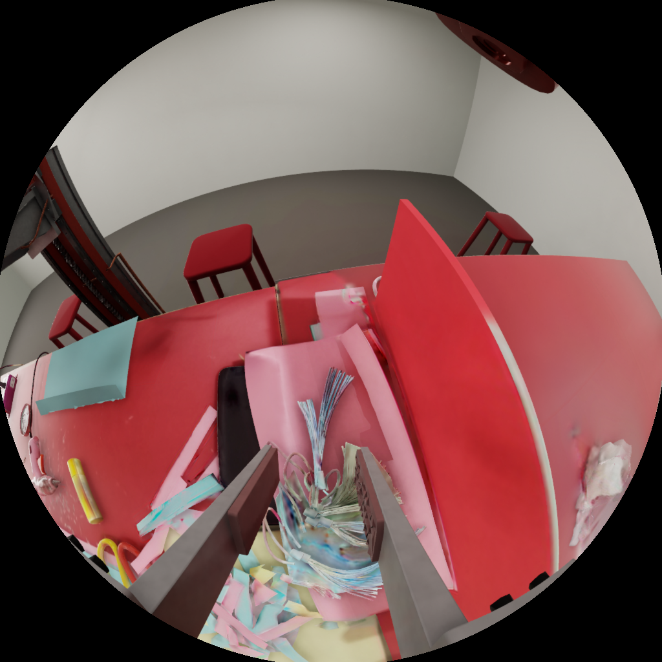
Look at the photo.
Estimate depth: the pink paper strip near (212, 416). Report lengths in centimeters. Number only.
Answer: 20.7
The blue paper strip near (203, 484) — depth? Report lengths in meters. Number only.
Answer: 0.162
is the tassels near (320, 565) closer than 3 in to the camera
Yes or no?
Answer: no
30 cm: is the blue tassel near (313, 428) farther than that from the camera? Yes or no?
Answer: no
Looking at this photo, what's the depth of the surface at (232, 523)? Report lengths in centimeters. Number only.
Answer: 4.5
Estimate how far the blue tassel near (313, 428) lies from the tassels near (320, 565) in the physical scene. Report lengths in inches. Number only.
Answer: 5.0
